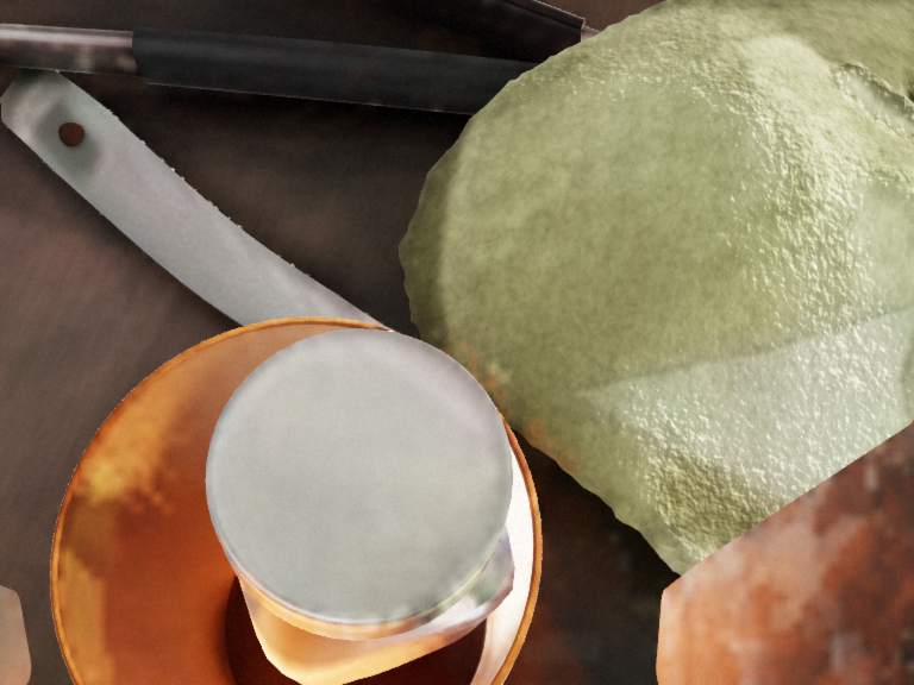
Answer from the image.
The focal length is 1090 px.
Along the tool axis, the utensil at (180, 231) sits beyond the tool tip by 6.5 inches.
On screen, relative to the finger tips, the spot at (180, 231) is higher.
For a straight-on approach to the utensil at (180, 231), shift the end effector 2.3 inches to the left and 0.1 inches up.
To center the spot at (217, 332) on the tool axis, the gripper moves 1.9 inches to the left and 0.8 inches down.
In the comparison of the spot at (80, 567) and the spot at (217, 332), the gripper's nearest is the spot at (80, 567).
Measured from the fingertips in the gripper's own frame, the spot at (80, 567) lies 1.9 inches to the left, 0.9 inches down and 1.8 inches forward.
